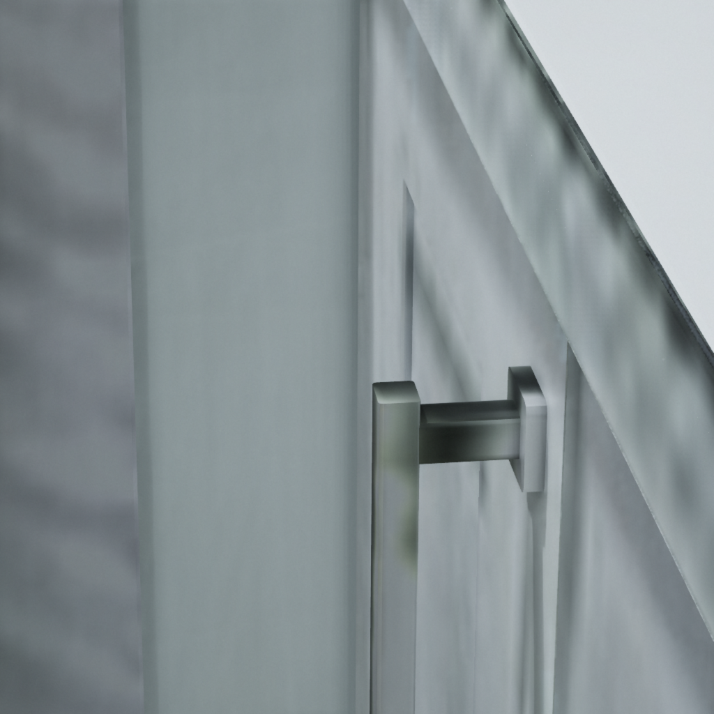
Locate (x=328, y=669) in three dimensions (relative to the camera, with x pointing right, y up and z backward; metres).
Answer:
(-0.009, -0.096, -0.862)

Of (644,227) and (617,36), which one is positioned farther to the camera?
(617,36)

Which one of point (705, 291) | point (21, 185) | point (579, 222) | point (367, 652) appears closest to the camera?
point (705, 291)

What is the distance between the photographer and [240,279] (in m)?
0.805

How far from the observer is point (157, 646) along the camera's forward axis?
0.851 meters

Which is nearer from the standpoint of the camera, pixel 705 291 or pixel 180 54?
pixel 705 291

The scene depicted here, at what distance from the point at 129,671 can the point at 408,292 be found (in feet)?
0.597

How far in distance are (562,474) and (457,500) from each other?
0.145 metres

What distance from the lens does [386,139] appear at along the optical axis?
72.5 cm

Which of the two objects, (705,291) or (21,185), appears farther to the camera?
(21,185)

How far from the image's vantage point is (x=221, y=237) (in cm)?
79.9

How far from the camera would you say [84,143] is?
0.762m

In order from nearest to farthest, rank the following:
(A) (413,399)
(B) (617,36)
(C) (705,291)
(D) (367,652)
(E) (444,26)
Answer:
(C) (705,291) → (B) (617,36) → (E) (444,26) → (A) (413,399) → (D) (367,652)

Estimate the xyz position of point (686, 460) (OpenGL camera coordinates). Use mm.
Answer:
(36, -11, -311)

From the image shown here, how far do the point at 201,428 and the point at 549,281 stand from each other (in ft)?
1.456

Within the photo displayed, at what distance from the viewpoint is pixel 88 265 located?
0.777 metres

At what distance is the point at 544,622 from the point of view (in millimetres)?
536

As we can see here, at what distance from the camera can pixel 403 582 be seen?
0.539 meters

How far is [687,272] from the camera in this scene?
32.0 cm

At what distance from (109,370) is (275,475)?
6.9 cm

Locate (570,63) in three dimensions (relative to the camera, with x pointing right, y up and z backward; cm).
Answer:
(2.9, 4.0, -38.8)

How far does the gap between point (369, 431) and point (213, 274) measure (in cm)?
6.4

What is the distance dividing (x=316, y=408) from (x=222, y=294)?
0.046m
